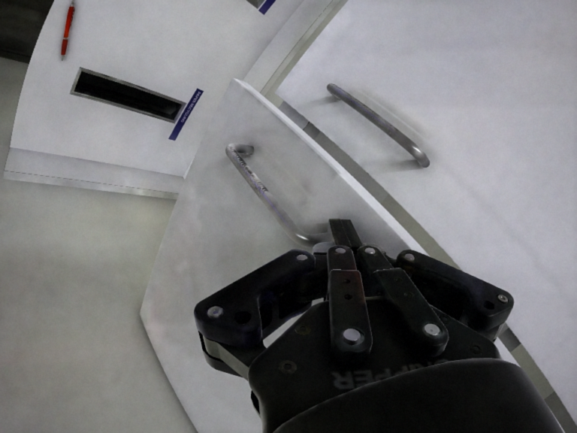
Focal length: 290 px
[request] Camera distance of point (388,337)? (Unit: inches) Number only.
[reply] 3.2
[request] please estimate depth for point (432,222)
(Unit: inches) Number only.
[reply] 7.7
[request] What's the distance from my viewpoint to the red pen near (65,39)? (Unit: inches) Number only.
[reply] 15.4
[request] Distance of point (489,137) from the lens? (Unit: inches) Number only.
[reply] 6.7
